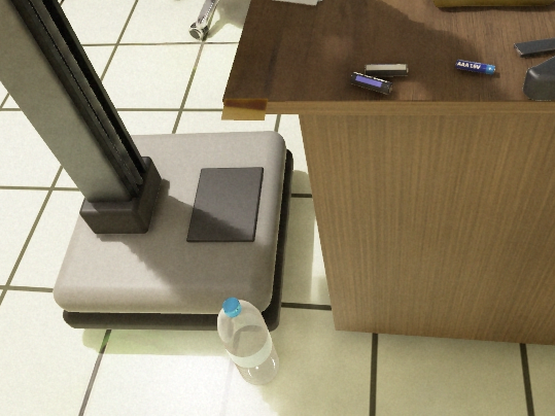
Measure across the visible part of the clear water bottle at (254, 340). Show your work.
Real size: about 8.6 cm
Edges: (228, 353), (269, 333)
Size in pixels = sqrt((269 - 228)^2 + (353 - 333)^2) = 46 px
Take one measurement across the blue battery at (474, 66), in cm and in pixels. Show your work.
Real size: about 4.4 cm
Edges: (456, 63), (495, 70)
Size in pixels = sqrt((495 - 456)^2 + (70 - 63)^2) = 40 px
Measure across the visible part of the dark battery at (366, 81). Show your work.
Real size: about 5.0 cm
Edges: (351, 77), (392, 89)
Size in pixels = sqrt((392 - 351)^2 + (89 - 77)^2) = 43 px
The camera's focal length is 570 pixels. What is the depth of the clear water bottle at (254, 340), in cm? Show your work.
Depth = focal length * real size / size in pixels = 570 * 8.6 / 46 = 106.6 cm
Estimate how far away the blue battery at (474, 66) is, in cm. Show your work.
Depth = focal length * real size / size in pixels = 570 * 4.4 / 40 = 62.7 cm
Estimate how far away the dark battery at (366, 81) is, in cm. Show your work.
Depth = focal length * real size / size in pixels = 570 * 5.0 / 43 = 66.3 cm
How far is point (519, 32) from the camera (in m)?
0.701
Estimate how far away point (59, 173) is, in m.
1.653
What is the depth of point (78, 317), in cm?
125.9
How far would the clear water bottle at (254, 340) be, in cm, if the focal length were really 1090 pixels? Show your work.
Depth = focal length * real size / size in pixels = 1090 * 8.6 / 46 = 203.8 cm
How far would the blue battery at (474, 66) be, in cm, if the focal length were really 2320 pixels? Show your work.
Depth = focal length * real size / size in pixels = 2320 * 4.4 / 40 = 255.2 cm
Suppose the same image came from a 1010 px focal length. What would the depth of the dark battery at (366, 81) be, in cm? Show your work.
Depth = focal length * real size / size in pixels = 1010 * 5.0 / 43 = 117.4 cm
